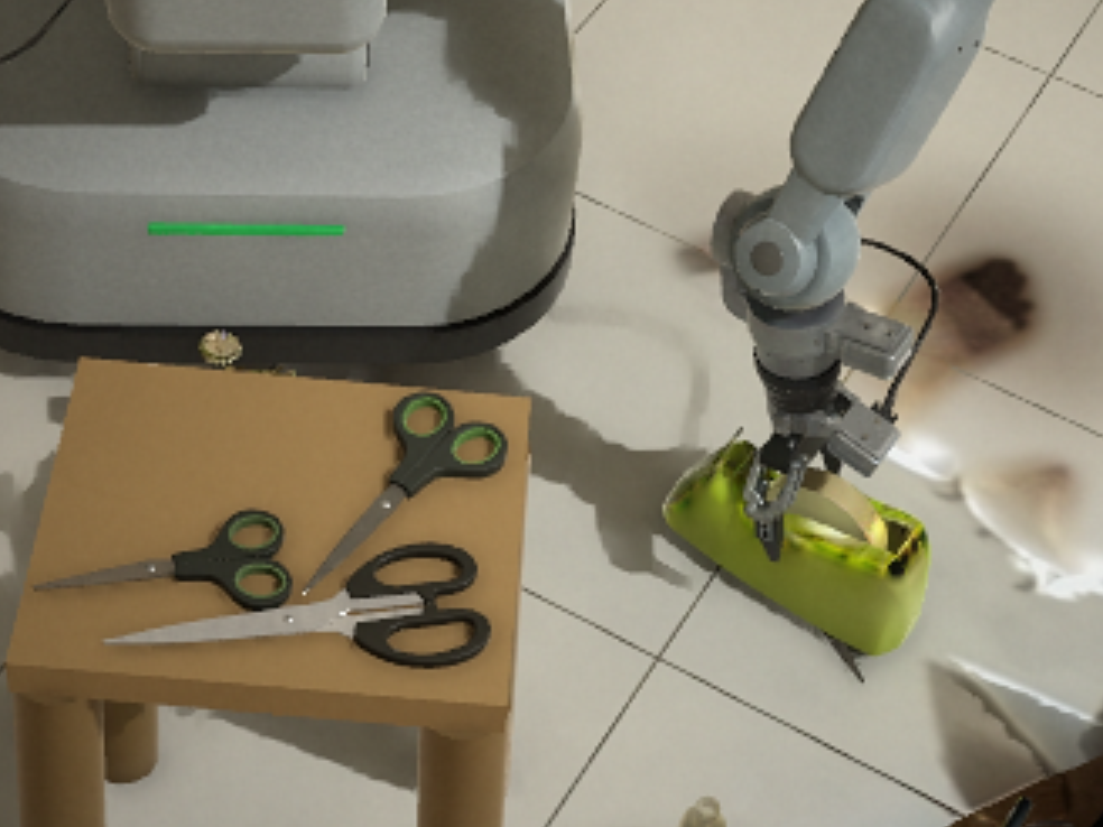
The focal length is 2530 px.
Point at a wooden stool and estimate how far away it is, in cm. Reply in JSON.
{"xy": [132, 489], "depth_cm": 157.1}
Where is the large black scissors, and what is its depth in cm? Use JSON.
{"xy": [368, 593], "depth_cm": 152.3}
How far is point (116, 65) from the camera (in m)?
2.113
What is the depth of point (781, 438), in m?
1.986
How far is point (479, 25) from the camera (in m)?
2.193
